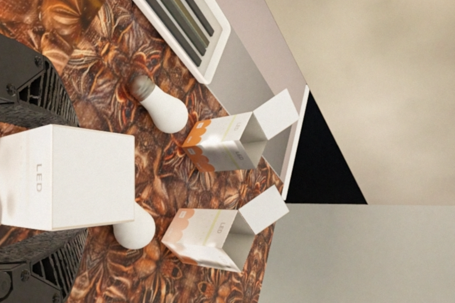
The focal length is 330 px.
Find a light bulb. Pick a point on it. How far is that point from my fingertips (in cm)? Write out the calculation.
Where the fingertips would meet: at (78, 178), depth ≈ 19.7 cm
Light bulb: at (143, 91), depth ≈ 35.0 cm
Forward = object depth - fingertip depth = 35.0 - 19.7 = 15.3 cm
Right of the fingertips ≈ 1.1 cm
Down from the fingertips ≈ -9.0 cm
Distance = √(forward² + right² + down²) = √(15.3² + 1.1² + (-9.0)²) = 17.8 cm
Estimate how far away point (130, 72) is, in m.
0.366
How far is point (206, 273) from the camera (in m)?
0.452
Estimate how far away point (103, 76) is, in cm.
33.9
